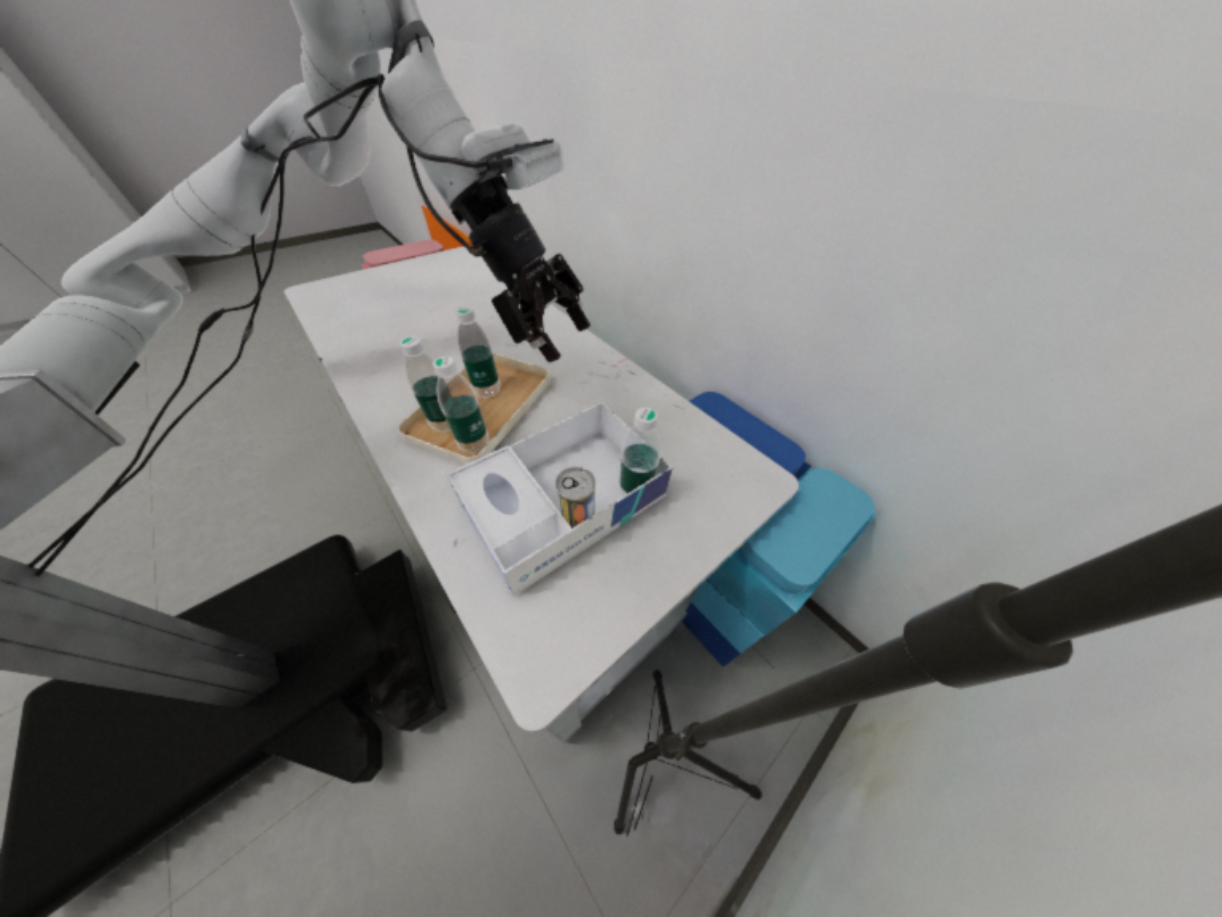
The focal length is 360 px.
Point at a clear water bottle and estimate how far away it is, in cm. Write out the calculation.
Location: (487, 379)
Edge pixels: (468, 323), (487, 397)
Span in the image = sqrt((487 - 468)^2 + (397 - 323)^2) = 76 px
Real span ≈ 16.0 cm
Distance from the camera = focal length * real span / span in the image = 360 * 16.0 / 76 = 75.8 cm
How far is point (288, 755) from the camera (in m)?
0.724
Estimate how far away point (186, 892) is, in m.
0.677
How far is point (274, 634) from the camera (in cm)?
85.5
